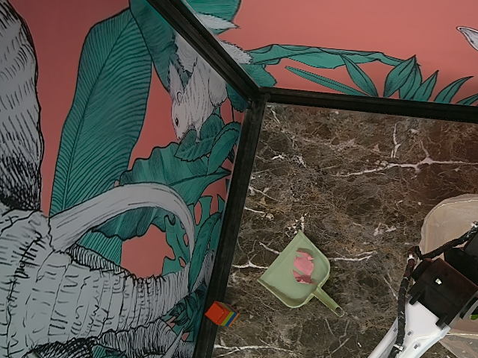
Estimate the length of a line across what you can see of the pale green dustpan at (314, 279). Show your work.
Actual size ~ 11.1 cm
Opposite edges: (291, 307), (329, 263)
Size in pixels = sqrt((329 - 291)**2 + (307 - 263)**2) = 58 px
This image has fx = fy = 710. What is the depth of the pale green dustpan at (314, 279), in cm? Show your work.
Depth = focal length * actual size / size in pixels = 710 * 11.1 / 58 = 135.9 cm
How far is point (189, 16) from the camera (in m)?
1.179
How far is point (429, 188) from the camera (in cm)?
133.6
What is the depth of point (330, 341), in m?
1.323
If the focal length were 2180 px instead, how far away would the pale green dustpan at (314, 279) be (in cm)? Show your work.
Depth = focal length * actual size / size in pixels = 2180 * 11.1 / 58 = 417.2 cm
